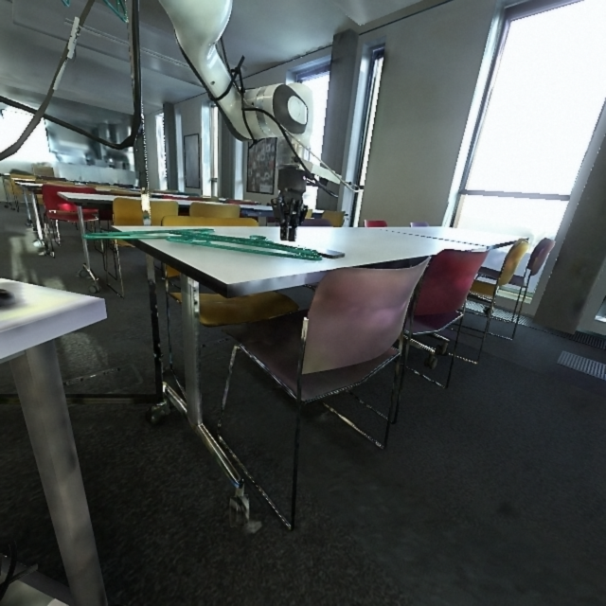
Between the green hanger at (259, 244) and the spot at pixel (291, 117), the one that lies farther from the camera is the green hanger at (259, 244).
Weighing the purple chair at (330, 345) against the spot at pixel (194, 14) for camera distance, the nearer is the spot at pixel (194, 14).
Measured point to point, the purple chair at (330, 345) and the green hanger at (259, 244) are 30.3 cm apart.
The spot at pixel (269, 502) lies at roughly 89.1 cm from the camera.
